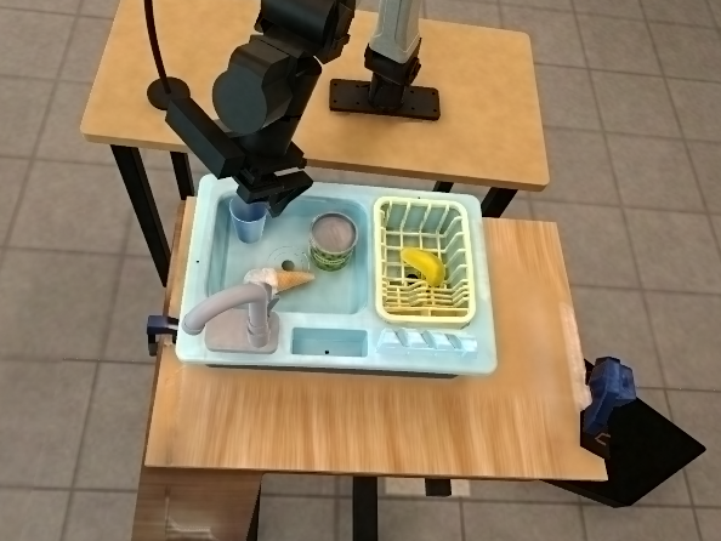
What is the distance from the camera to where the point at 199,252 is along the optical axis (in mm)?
721

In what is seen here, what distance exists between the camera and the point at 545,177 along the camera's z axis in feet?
3.318

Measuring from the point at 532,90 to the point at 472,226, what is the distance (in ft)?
1.469

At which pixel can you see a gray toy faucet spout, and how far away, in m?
[225,299], 0.524 m

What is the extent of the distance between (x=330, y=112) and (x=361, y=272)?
1.212 ft

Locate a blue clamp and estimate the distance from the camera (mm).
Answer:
(611, 391), 730 mm

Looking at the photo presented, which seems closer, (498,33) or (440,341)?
(440,341)

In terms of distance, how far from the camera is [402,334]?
699mm

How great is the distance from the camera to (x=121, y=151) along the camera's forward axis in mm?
1014

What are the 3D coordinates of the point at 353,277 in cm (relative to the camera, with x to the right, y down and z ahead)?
(-1.0, 1.0, 79.6)

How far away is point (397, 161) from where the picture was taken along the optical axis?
3.212 ft

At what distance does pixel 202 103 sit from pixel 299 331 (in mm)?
493

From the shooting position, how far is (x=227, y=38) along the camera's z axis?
1053 millimetres

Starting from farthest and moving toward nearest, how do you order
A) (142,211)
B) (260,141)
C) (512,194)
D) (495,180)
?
(142,211)
(512,194)
(495,180)
(260,141)

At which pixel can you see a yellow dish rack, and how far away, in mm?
(423, 319), 715 mm

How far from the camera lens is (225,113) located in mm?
514

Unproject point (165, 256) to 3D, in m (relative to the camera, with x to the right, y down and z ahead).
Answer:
(-0.476, -0.034, 1.366)

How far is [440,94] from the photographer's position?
106.7cm

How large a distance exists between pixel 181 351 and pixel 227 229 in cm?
21.0

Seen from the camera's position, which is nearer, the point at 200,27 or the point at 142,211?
the point at 200,27
